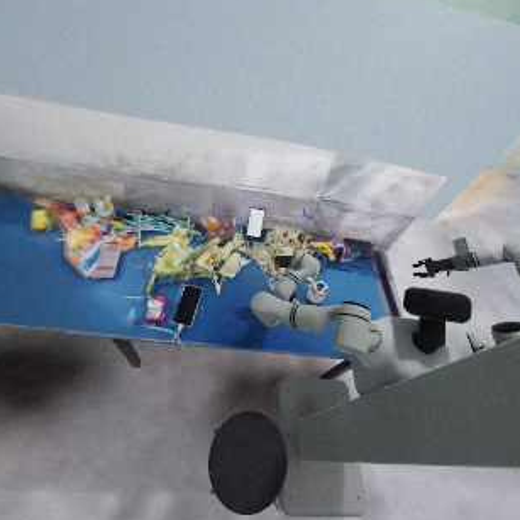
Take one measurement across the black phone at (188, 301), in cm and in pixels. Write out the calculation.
True size ≈ 16.2 cm
Edges: (181, 325), (193, 286)
Apparent size = √((193 − 181)² + (325 − 286)²) = 41 px
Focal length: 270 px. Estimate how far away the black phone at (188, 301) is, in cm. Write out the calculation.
Depth = focal length × true size ÷ apparent size = 270 × 16.2 ÷ 41 = 106.7 cm
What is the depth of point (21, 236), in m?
1.190
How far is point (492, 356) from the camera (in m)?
0.449
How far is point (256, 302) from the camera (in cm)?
79.5
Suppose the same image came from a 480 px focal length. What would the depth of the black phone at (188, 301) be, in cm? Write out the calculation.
Depth = focal length × true size ÷ apparent size = 480 × 16.2 ÷ 41 = 189.7 cm
